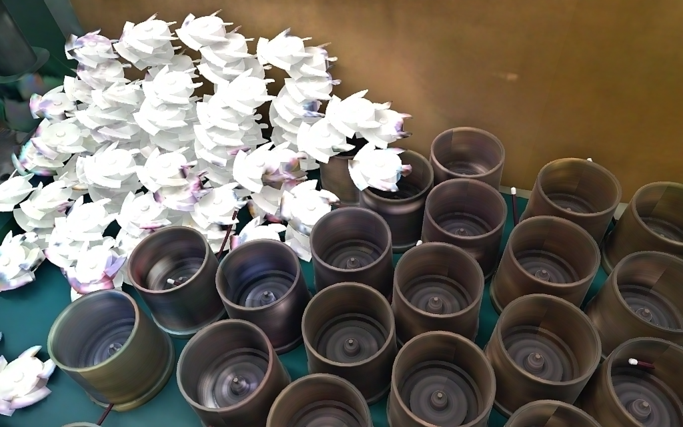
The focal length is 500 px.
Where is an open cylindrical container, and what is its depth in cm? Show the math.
Pixel: (135, 347)
Edge pixels: (76, 299), (147, 401)
Size in the image = √((147 - 76)² + (401 - 299)²) = 124 px
Real size ≈ 8.4 cm
Distance from the camera = focal length × real size / size in the image = 500 × 8.4 / 124 = 33.9 cm
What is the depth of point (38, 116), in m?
0.46
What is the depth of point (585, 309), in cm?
35.3
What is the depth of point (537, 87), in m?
0.39
